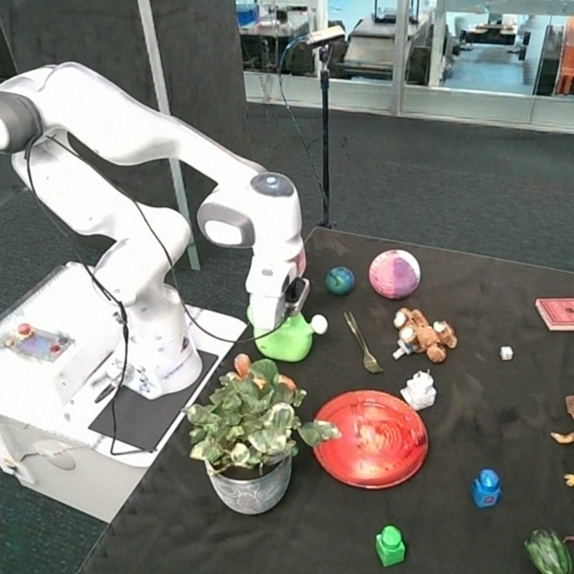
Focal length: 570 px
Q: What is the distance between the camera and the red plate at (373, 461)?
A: about 3.1 feet
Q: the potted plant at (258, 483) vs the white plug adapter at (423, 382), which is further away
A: the white plug adapter
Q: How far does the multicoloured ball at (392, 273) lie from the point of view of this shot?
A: about 4.0 feet
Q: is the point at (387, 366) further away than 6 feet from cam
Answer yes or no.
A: no
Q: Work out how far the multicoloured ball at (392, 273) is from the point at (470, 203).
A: about 5.2 feet
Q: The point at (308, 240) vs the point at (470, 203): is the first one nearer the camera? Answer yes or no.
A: yes
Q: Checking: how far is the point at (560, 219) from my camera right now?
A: about 8.1 feet
